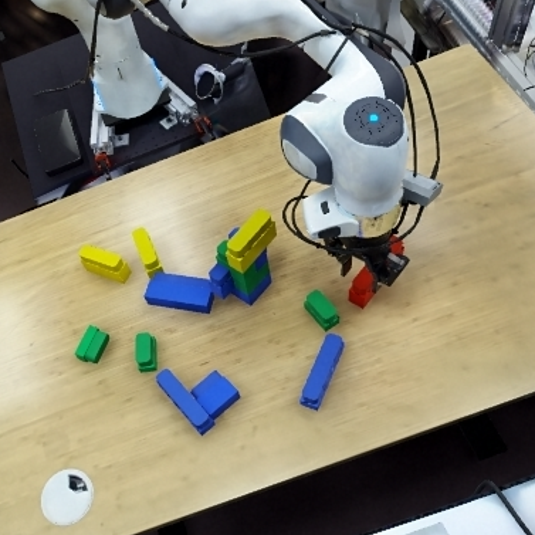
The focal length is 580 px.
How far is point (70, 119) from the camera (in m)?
1.479
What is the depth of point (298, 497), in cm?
162.9
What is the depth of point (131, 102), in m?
1.346
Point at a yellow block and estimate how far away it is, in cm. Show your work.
Position in the image: (95, 260)
Opposite edges: (79, 254), (131, 273)
Span in the image = √((131 - 79)² + (273 - 254)²) = 55 px
True span ≈ 10.9 cm
Distance from the camera = focal length · true span / span in the image = 580 · 10.9 / 55 = 114.9 cm
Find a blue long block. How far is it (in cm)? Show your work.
Position in the image: (193, 293)
Opposite edges: (147, 287), (214, 297)
Span in the image = √((214 - 147)² + (297 - 287)²) = 68 px
True span ≈ 13.1 cm
Distance from the camera = focal length · true span / span in the image = 580 · 13.1 / 68 = 111.7 cm
